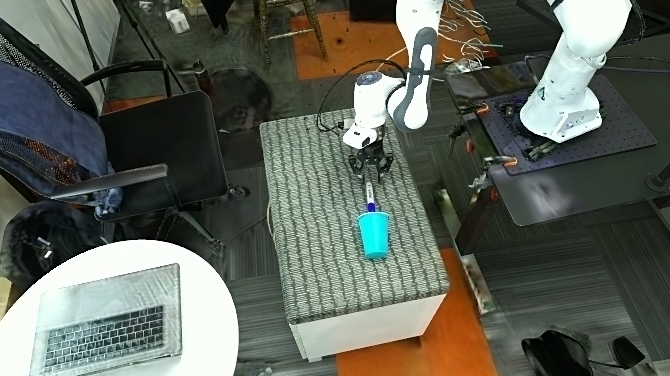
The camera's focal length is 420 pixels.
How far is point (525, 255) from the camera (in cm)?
189.5
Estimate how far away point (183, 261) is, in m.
1.09
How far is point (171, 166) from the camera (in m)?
1.53
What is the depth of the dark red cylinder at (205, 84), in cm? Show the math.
Physical span: about 25.6 cm
Endpoints: (196, 62), (214, 105)
Apparent span = sqrt((214 - 196)^2 + (105 - 62)^2) = 47 px
Depth = focal length * physical span / apparent span = 420 * 25.6 / 47 = 228.8 cm
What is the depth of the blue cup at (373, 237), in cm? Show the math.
Physical span: about 13.3 cm
Endpoints: (373, 212), (373, 257)
Apparent span = 257 - 212 = 45 px
Depth = focal length * physical span / apparent span = 420 * 13.3 / 45 = 124.1 cm
